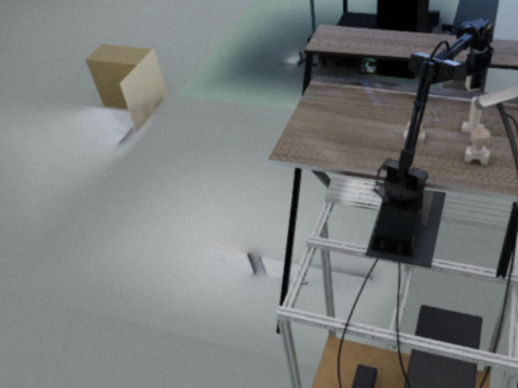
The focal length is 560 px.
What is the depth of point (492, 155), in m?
1.532
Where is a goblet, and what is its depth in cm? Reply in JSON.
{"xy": [480, 138], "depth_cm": 144.9}
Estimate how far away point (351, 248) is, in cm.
132.5
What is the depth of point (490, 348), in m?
1.582
